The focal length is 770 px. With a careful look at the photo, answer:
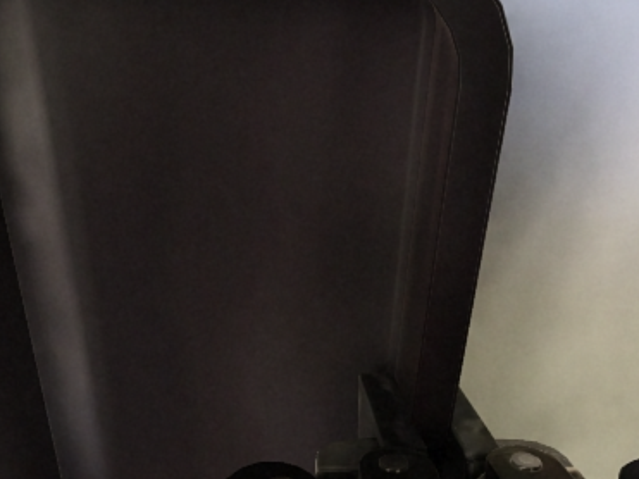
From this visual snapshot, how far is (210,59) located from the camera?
14.2 cm

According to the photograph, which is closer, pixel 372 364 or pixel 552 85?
pixel 552 85

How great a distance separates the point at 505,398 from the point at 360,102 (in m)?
0.09

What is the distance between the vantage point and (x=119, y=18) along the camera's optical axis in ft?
0.47

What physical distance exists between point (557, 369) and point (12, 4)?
14.2 centimetres

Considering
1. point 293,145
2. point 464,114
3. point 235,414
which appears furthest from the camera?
point 235,414

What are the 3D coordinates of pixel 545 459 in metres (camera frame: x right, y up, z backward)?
(0.035, -0.035, -0.129)

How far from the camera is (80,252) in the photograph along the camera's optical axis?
0.18m

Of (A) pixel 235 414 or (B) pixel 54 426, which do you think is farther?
(B) pixel 54 426

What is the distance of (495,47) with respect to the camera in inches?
4.09

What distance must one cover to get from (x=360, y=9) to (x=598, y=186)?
6.2cm

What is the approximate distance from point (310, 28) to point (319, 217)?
3.9 cm

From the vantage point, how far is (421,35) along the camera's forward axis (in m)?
0.13

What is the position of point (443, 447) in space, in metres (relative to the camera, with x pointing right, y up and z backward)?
(0.022, -0.038, -0.146)

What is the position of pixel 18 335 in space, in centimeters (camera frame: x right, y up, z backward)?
(-7.8, -2.5, -19.3)

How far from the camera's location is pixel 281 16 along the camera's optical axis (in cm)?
13.4

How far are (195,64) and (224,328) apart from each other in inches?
2.54

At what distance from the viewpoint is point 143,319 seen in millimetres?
185

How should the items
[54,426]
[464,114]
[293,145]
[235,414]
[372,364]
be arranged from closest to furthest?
1. [464,114]
2. [293,145]
3. [372,364]
4. [235,414]
5. [54,426]

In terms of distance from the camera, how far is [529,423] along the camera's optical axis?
19.5 cm

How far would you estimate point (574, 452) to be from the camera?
0.642 feet

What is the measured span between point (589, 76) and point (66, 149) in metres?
0.11

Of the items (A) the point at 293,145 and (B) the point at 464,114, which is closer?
(B) the point at 464,114
